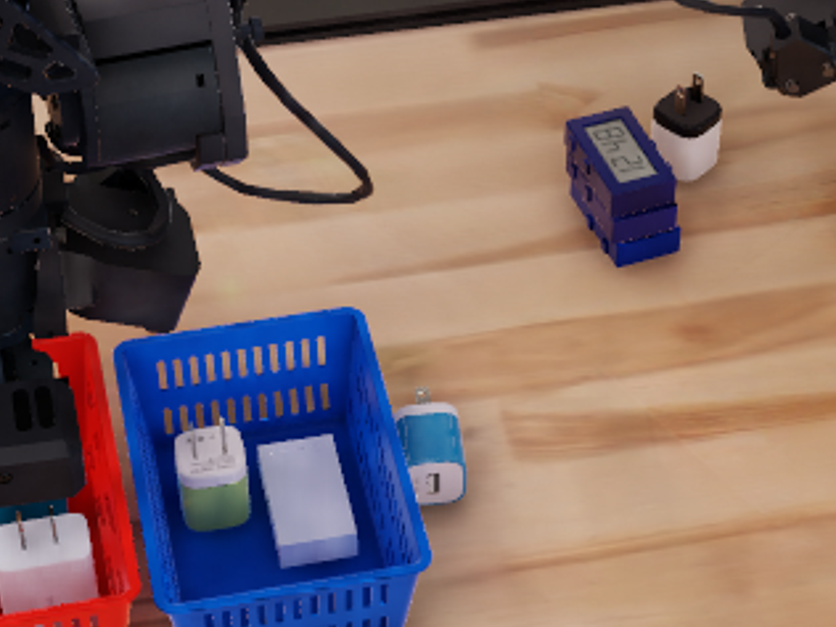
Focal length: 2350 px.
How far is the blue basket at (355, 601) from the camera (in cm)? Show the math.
Real span ~ 11.0 cm
Edges: (137, 510), (407, 464)
Apparent span = sqrt((407 - 137)**2 + (510 - 464)**2) = 274 px
Distance = focal length * real span / apparent span = 2350 * 11.0 / 274 = 94.3 cm
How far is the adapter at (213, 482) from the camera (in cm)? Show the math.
Real span ~ 4.3 cm
Edges: (206, 428), (219, 528)
Apparent span = sqrt((219 - 206)**2 + (528 - 428)**2) = 101 px
Distance = focal length * real span / apparent span = 2350 * 4.3 / 101 = 100.0 cm
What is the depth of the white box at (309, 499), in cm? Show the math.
Real span ~ 3.4 cm
Edges: (267, 509), (346, 492)
Apparent span = sqrt((346 - 267)**2 + (509 - 492)**2) = 81 px
Distance = focal length * real span / apparent span = 2350 * 3.4 / 81 = 98.6 cm
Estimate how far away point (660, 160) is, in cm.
111.0
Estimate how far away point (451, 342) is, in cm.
108.6
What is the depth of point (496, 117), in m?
1.203
